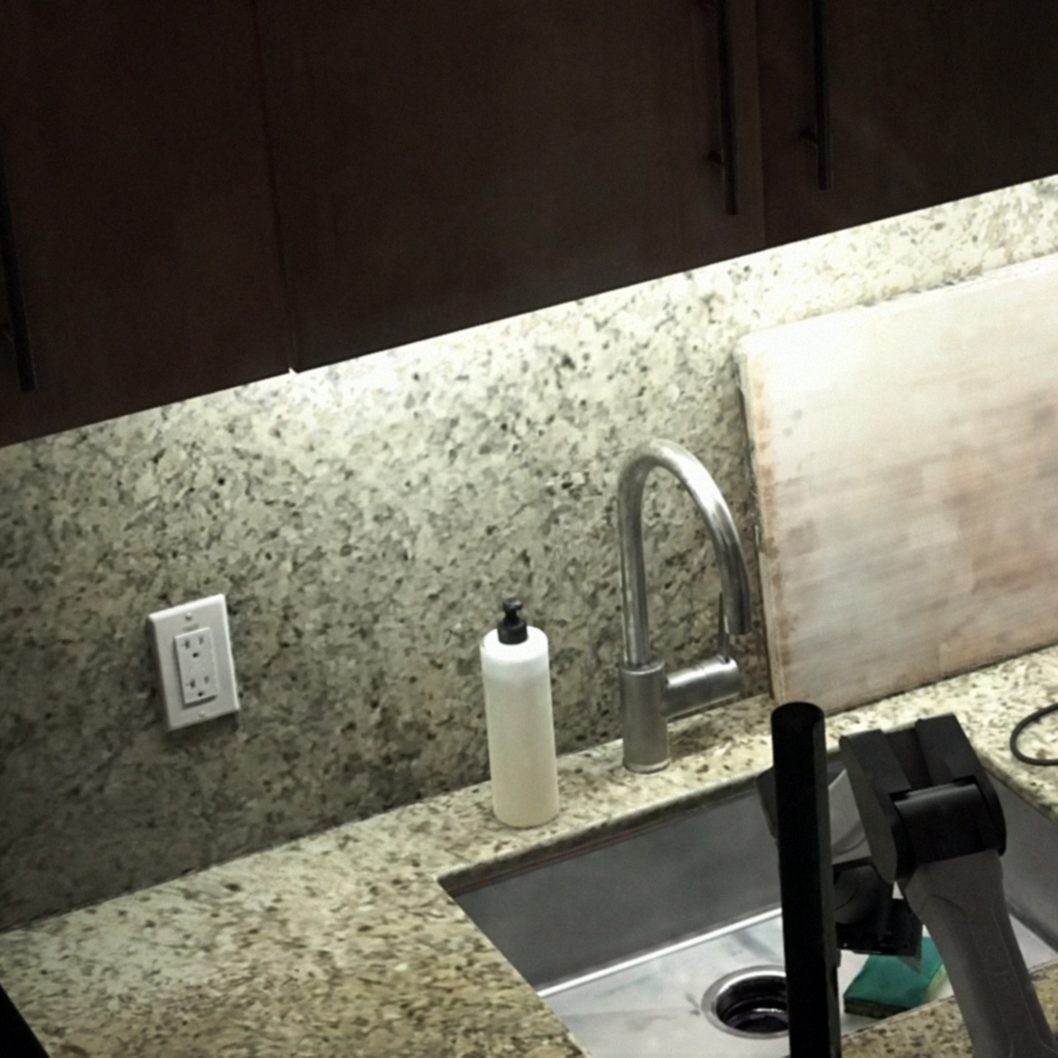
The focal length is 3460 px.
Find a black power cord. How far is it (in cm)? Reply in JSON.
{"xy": [1014, 735], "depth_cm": 316.1}
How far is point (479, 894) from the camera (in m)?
3.046
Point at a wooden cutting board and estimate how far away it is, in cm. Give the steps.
Position in the image: (974, 501)
Edges: (914, 290), (955, 673)
Span in pixels = √((955 − 914)² + (673 − 290)²) = 385 px
True span ≈ 37.8 cm
Distance from the camera = focal length × true span ÷ span in pixels = 3460 × 37.8 ÷ 385 = 339.7 cm
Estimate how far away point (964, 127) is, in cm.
276.4
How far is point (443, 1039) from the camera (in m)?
2.800
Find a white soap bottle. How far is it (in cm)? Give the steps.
Position in the image: (529, 692)
Edges: (487, 729), (553, 724)
Span in pixels = √((553 − 487)² + (729 − 724)²) = 66 px
True span ≈ 5.8 cm
Distance from the camera = focal length × true span ÷ span in pixels = 3460 × 5.8 ÷ 66 = 304.1 cm
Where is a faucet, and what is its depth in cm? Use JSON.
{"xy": [665, 697], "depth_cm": 313.1}
